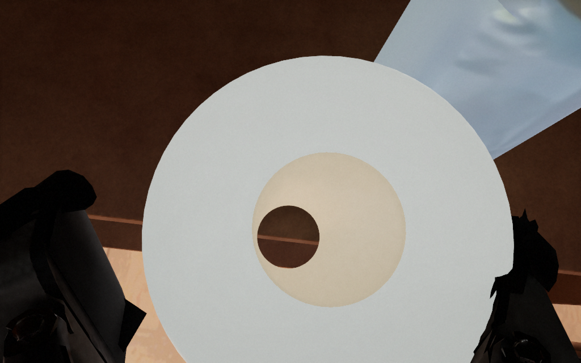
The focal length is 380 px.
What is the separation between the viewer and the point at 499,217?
0.324ft

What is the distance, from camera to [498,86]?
0.591 feet

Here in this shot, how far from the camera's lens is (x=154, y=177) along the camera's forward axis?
0.104 m

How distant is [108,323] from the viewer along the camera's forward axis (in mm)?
106

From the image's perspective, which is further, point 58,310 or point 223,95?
point 223,95

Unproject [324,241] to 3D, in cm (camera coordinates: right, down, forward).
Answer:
(1.9, 3.4, 21.7)

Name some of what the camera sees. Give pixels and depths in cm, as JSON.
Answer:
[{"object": "large white roll", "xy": [416, 271], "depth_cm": 9.7}]

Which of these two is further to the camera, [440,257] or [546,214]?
[546,214]

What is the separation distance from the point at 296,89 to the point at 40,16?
31.2cm

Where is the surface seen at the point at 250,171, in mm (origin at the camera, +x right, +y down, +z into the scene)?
(-11, -3, 102)

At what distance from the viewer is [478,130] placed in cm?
21.0

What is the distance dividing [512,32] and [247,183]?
5.31 inches

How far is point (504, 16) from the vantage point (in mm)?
159

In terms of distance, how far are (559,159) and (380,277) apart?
11.63 inches

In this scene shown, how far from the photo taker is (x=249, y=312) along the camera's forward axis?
95 millimetres

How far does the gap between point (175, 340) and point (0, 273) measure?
4.1cm

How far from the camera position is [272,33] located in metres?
0.325

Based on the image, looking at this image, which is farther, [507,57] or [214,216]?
[507,57]
